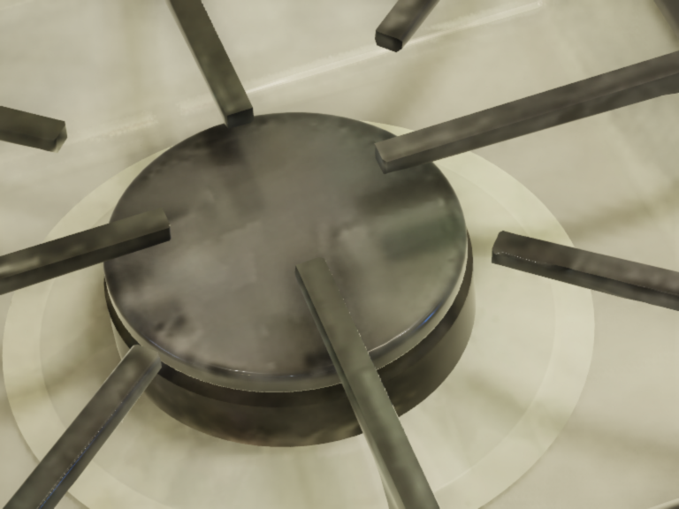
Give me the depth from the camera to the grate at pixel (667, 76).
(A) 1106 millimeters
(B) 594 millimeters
(B) 594 millimeters
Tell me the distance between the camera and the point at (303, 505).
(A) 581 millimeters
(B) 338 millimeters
(A) 581 millimeters
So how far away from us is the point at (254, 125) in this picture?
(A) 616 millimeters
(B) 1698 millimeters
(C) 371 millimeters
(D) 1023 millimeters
(A) 616 millimeters
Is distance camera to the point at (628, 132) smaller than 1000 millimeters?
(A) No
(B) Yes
(B) Yes
